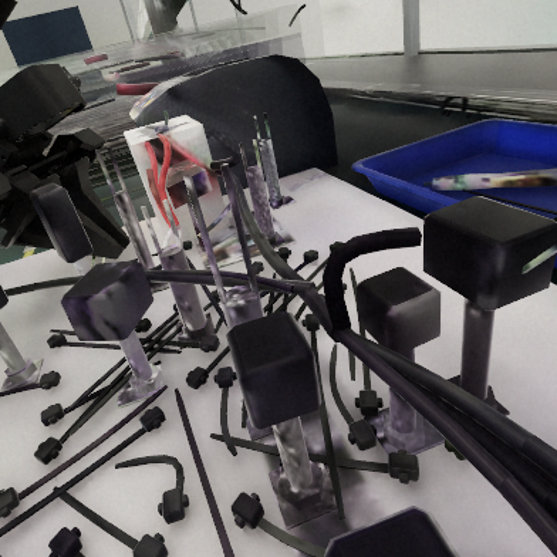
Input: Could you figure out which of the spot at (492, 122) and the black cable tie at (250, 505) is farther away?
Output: the spot at (492, 122)
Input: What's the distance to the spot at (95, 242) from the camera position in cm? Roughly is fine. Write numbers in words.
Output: twenty-nine centimetres
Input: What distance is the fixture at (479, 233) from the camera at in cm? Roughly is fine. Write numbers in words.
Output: eleven centimetres
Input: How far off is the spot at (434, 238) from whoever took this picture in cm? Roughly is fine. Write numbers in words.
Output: thirteen centimetres
